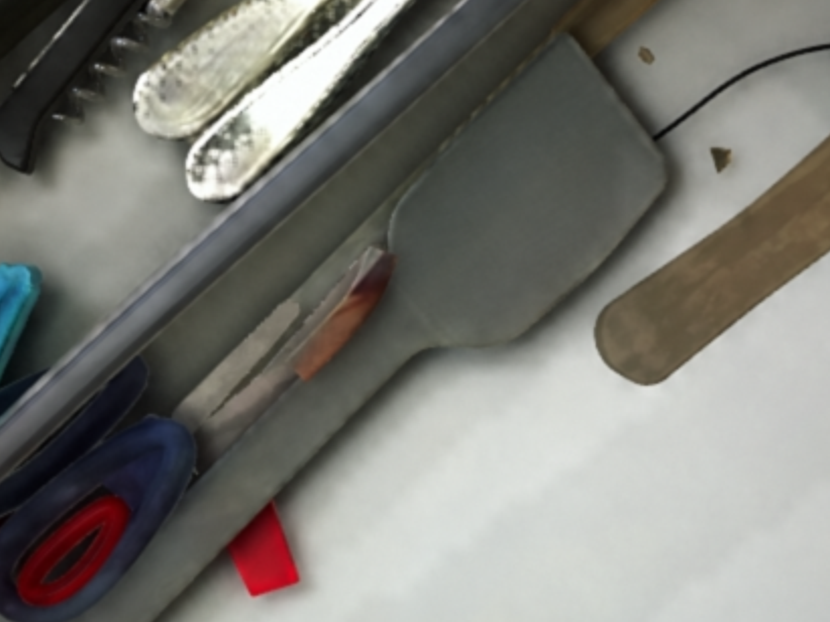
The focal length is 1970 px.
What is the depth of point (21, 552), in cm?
57.7
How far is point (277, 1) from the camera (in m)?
0.581
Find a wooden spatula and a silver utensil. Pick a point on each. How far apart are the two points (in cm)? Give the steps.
Wooden spatula: pixel (667, 314), depth ≈ 57.2 cm
Silver utensil: pixel (291, 108), depth ≈ 57.8 cm
Gap across the image ≈ 12.5 cm
Depth gap = 57.8 - 57.2 = 0.6 cm
Straight-line distance = sqrt(gap across the image^2 + depth gap^2) = sqrt(12.5^2 + 0.6^2) = 12.5 cm
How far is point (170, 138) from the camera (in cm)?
58.3
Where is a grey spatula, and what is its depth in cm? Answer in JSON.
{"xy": [574, 174], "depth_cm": 56.8}
